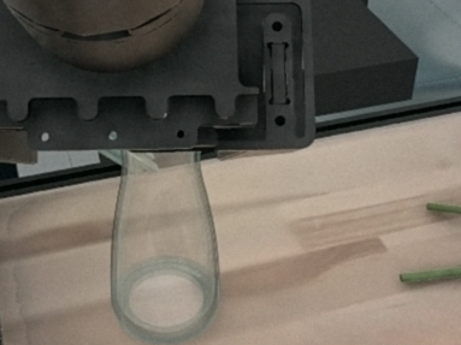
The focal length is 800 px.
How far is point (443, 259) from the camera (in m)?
0.462
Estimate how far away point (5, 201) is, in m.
0.504
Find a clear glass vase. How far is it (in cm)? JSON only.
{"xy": [154, 266], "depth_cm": 38.1}
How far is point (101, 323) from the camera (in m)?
0.423
